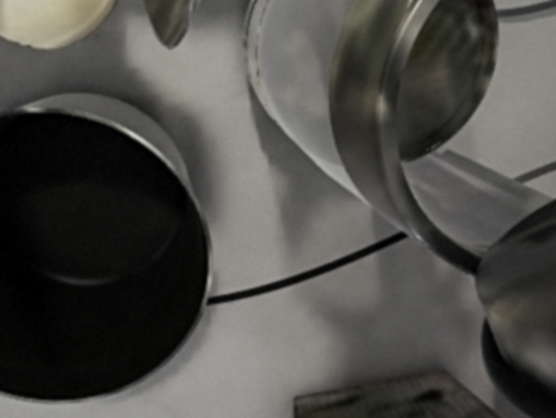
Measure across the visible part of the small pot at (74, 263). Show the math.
Physical size: about 18.3 cm
Opposite edges: (1, 112), (97, 399)
Apparent size = sqrt((97 - 1)^2 + (399 - 112)^2) = 303 px
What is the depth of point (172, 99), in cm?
39.5
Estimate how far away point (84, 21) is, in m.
0.205
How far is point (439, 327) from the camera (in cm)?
45.2
